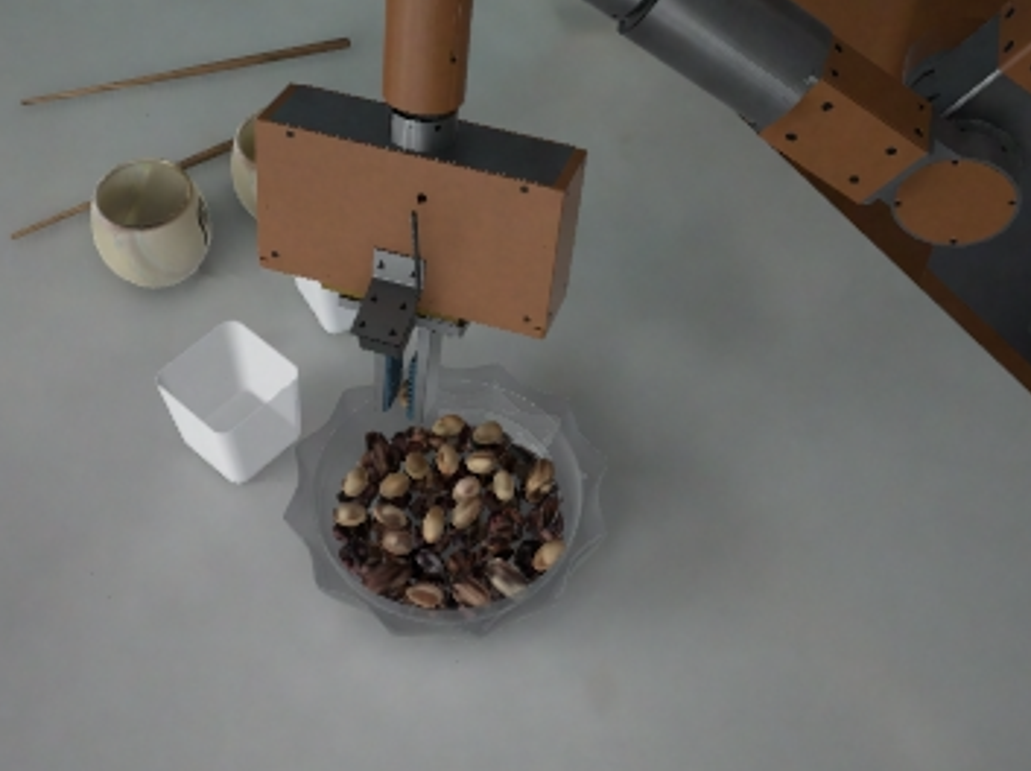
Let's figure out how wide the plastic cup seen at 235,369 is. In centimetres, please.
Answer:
8.1 centimetres.
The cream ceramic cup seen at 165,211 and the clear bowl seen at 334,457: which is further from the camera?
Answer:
The cream ceramic cup.
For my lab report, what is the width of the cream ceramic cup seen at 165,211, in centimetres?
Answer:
7.6 centimetres.
